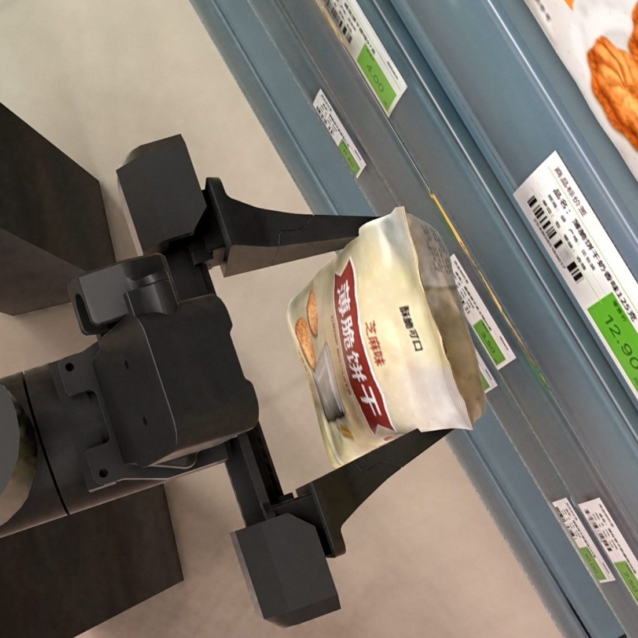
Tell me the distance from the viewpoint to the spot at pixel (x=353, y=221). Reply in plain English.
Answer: Its depth is about 522 mm.
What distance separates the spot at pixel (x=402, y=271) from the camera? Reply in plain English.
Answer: About 506 mm.
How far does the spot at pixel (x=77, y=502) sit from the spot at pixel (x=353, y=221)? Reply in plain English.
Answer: That's roughly 151 mm.
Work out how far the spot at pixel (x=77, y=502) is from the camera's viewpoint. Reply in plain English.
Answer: 488 mm from the camera.
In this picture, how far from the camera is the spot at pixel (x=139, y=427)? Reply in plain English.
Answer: The spot at pixel (x=139, y=427) sits about 451 mm away.
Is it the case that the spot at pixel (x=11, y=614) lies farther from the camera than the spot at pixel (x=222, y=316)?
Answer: yes
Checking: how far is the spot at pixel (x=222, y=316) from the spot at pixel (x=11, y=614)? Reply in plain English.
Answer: Around 603 mm.
